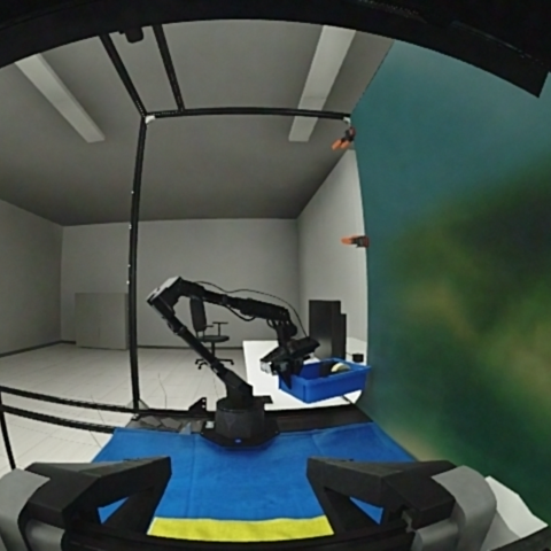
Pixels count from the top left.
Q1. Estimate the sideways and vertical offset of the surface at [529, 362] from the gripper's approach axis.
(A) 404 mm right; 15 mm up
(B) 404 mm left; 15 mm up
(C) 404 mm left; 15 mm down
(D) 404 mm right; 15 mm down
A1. (D) 404 mm right; 15 mm down

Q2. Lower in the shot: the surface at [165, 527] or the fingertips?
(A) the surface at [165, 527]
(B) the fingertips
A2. (A) the surface at [165, 527]

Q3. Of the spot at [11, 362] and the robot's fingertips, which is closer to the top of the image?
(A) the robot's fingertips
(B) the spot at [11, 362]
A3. (B) the spot at [11, 362]

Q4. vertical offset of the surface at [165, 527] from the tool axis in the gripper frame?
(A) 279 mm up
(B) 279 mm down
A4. (B) 279 mm down

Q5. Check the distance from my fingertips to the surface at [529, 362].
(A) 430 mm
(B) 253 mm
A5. (A) 430 mm

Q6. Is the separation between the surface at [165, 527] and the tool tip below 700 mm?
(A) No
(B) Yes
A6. (B) Yes

